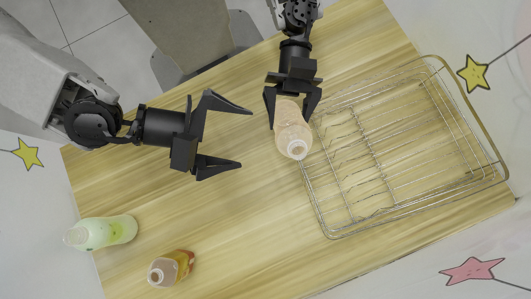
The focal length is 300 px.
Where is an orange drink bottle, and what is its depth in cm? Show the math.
Pixel: (299, 134)
Opposite edges: (274, 132), (309, 127)
Size in the image = sqrt((309 - 274)^2 + (132 - 127)^2) = 35 px
True size: about 5.8 cm
Distance from the camera = focal length * true size / size in the image = 300 * 5.8 / 35 = 49.7 cm
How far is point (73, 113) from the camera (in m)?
0.384
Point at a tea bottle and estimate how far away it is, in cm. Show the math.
Pixel: (170, 270)
Opposite edges: (164, 254), (178, 282)
Size in the image = sqrt((178 - 164)^2 + (282 - 254)^2) = 31 px
True size: about 6.7 cm
Distance from the camera = focal length * true size / size in the image = 300 * 6.7 / 31 = 64.8 cm
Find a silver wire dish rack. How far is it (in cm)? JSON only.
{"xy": [480, 124], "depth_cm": 64.2}
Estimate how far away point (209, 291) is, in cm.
72.9
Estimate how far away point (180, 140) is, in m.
0.361
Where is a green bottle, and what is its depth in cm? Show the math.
Pixel: (99, 227)
Opposite edges: (97, 217), (103, 247)
Size in the image = sqrt((103 - 97)^2 + (247 - 217)^2) = 31 px
True size: about 6.6 cm
Distance from the camera = focal length * true size / size in the image = 300 * 6.6 / 31 = 63.9 cm
